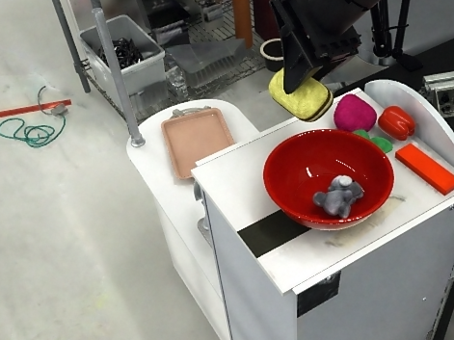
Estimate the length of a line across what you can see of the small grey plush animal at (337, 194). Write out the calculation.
True size: about 5.2 cm
Edges: (325, 212), (350, 178)
Size in the image = sqrt((350 - 325)^2 + (212 - 178)^2) = 42 px
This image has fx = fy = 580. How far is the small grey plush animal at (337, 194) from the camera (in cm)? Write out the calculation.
Depth = focal length * true size / size in the image = 580 * 5.2 / 42 = 71.8 cm
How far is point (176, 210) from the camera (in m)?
1.247
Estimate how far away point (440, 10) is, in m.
1.695
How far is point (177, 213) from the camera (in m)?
1.241
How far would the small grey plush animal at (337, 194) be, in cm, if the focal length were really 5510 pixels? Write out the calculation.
Depth = focal length * true size / size in the image = 5510 * 5.2 / 42 = 682.2 cm
